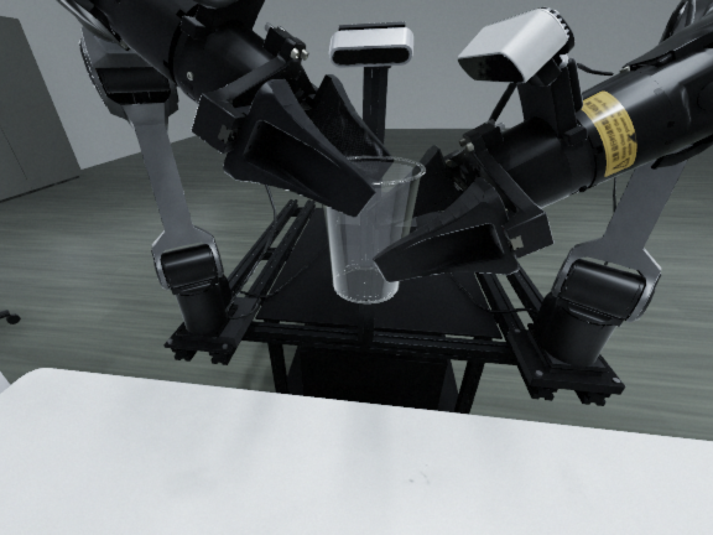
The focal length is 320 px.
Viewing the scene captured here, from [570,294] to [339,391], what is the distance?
675mm

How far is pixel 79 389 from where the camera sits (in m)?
0.478

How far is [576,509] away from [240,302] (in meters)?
0.574

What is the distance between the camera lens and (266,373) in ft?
4.777

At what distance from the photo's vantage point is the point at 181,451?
1.330 ft

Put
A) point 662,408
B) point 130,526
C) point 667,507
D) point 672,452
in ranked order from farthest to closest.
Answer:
1. point 662,408
2. point 672,452
3. point 667,507
4. point 130,526

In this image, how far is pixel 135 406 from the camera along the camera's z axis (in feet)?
1.500

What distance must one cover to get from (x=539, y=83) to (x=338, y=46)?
9.53 inches

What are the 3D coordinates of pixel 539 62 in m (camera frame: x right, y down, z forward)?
(0.080, -0.091, 0.151)

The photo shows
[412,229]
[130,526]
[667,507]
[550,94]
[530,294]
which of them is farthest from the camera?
[412,229]

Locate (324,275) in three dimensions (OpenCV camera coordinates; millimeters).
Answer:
(-89, 22, 813)

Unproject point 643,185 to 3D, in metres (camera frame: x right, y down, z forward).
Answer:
(0.342, -0.099, 0.420)

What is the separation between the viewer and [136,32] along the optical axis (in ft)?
0.579

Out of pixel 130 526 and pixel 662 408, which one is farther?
pixel 662 408

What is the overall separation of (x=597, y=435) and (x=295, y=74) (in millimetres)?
563

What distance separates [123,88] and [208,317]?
1.150 ft

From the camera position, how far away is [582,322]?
0.461m

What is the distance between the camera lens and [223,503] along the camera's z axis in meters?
0.358

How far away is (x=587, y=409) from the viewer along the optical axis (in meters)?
1.374

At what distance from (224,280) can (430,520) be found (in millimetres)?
467

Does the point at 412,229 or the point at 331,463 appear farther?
the point at 412,229

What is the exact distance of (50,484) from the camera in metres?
0.361

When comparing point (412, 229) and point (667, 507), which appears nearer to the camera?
point (667, 507)
